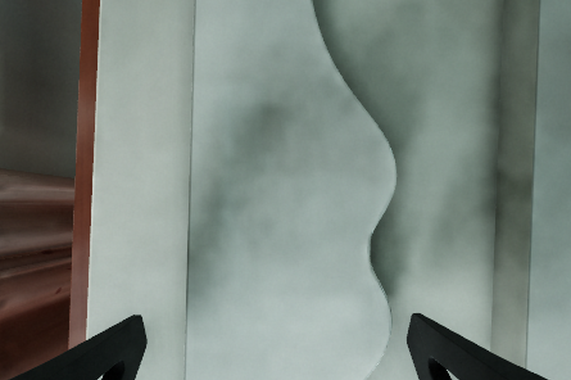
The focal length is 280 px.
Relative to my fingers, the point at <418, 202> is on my right.
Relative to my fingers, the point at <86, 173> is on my left.
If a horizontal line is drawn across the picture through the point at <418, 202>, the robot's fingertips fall below it.
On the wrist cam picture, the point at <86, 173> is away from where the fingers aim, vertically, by 31 millimeters up.
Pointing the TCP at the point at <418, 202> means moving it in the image up.
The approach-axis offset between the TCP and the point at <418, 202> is 35 millimeters.
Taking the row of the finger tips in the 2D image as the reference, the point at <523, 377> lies below it.
